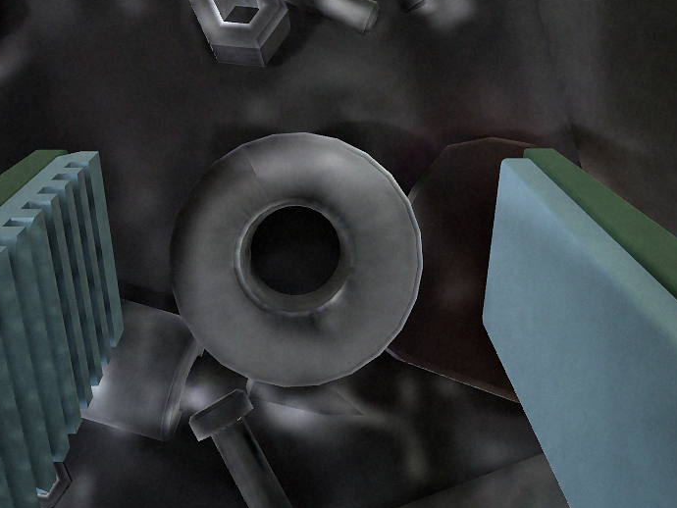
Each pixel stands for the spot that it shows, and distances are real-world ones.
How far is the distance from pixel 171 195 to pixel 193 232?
0.96 inches

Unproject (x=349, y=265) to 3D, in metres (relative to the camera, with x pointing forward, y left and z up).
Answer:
(0.086, -0.001, -0.001)

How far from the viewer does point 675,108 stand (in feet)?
0.29

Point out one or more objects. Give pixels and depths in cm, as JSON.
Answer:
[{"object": "steel spacer", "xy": [357, 314], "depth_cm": 8.4}]

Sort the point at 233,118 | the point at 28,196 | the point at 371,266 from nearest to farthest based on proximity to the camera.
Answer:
1. the point at 28,196
2. the point at 371,266
3. the point at 233,118

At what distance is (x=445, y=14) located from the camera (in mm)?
110

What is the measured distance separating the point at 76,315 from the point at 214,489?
47mm

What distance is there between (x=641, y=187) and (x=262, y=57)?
0.196 ft

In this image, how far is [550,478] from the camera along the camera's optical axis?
0.316 ft

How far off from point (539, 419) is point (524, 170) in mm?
27

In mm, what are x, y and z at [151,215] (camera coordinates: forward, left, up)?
(107, 30, 6)

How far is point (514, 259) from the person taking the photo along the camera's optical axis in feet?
0.24

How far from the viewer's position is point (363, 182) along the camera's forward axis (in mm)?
86

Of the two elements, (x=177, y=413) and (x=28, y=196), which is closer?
(x=28, y=196)

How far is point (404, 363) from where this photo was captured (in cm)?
10.4

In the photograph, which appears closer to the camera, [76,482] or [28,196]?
[28,196]

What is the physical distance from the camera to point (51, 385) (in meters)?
0.06

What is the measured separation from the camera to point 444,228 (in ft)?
0.31
